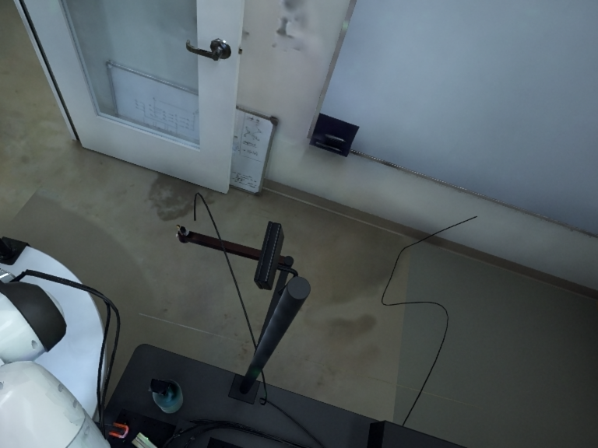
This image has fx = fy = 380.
Point (63, 226) and the bottle at (164, 399) are 1.60 m apart.
Point (63, 226) appears at a camera distance of 2.05 m.
As the crow flies, point (114, 138) to point (279, 92) is 1.04 m.
The photo places the bottle at (164, 399) at a depth of 0.83 m.
